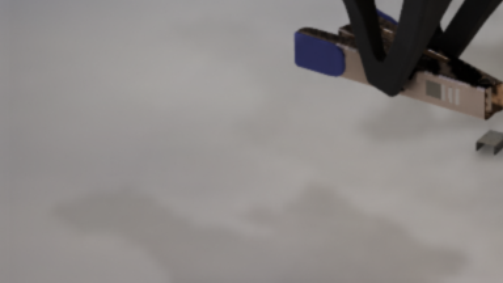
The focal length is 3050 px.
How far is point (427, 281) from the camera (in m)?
1.167
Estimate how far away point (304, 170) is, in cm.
125.5
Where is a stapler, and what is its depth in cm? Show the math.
Position in the image: (426, 85)
Opposite edges: (447, 108), (470, 65)
Span in pixels = sqrt((470 - 447)**2 + (108 - 65)**2) = 49 px
Actual span ~ 1.9 cm
Depth = focal length * actual span / span in pixels = 3050 * 1.9 / 49 = 118.3 cm
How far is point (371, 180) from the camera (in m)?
1.247
